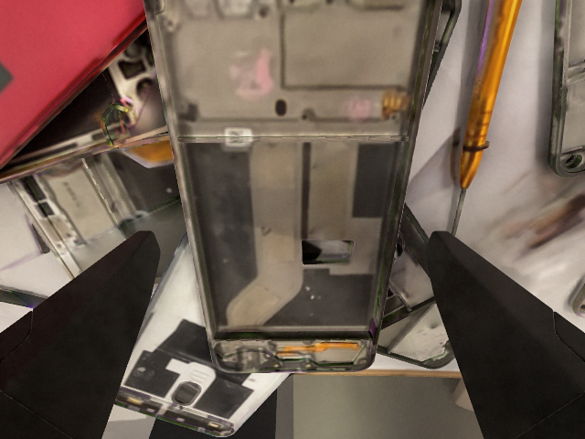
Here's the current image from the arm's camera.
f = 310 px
[INFO] measured depth of pixel (402, 10): 83 millimeters.
[INFO] measured depth of the small orange screwdriver at (480, 110): 119 millimeters.
[INFO] measured depth of pixel (69, 81): 105 millimeters.
[INFO] measured depth of pixel (314, 339): 140 millimeters.
[INFO] measured depth of pixel (404, 283): 142 millimeters.
[INFO] measured depth of pixel (515, 380): 65 millimeters.
